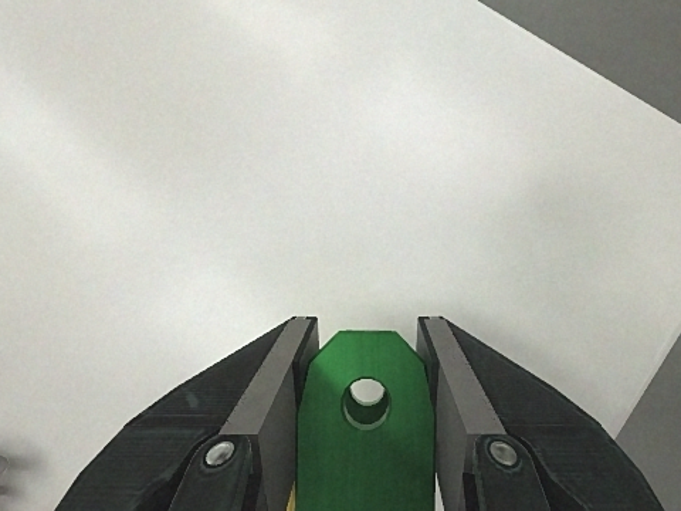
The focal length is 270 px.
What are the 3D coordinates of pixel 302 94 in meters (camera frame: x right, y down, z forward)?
(-0.020, -0.099, 0.168)

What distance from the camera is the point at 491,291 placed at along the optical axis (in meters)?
0.121

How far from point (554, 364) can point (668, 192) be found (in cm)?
11.7

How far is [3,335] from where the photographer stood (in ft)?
0.490

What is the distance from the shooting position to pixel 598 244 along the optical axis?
12.0 cm

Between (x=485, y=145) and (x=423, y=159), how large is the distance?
1.48 inches

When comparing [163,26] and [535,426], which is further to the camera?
[163,26]

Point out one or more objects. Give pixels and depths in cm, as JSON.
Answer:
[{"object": "green bracket", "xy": [359, 470], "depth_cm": 5.6}]

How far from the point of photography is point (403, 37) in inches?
6.73

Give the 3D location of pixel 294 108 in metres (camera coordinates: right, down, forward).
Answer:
(-0.025, -0.089, 0.166)

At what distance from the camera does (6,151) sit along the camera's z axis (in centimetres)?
18.1

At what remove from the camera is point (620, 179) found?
0.415 feet

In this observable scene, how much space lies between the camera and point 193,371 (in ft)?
0.433

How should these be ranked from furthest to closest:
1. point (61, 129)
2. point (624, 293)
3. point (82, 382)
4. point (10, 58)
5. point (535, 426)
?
point (10, 58) → point (61, 129) → point (82, 382) → point (624, 293) → point (535, 426)

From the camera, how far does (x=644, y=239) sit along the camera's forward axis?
0.117m

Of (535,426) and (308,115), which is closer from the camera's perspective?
(535,426)

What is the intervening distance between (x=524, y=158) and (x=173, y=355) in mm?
208

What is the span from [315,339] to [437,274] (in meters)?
0.078
